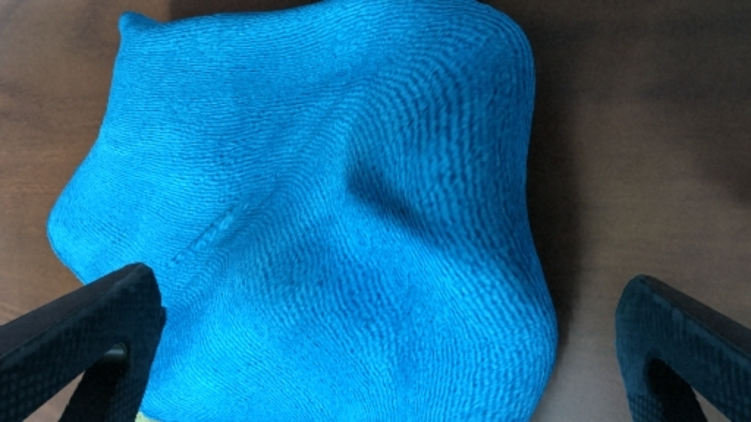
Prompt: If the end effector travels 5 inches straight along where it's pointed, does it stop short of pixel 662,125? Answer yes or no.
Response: no

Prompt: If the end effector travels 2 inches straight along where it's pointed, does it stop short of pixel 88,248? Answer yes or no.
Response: yes

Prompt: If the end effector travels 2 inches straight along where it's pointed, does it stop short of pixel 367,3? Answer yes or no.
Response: yes

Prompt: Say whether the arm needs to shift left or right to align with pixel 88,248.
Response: left

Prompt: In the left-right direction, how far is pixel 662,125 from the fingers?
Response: right: 7.1 centimetres

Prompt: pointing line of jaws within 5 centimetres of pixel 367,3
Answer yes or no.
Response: yes

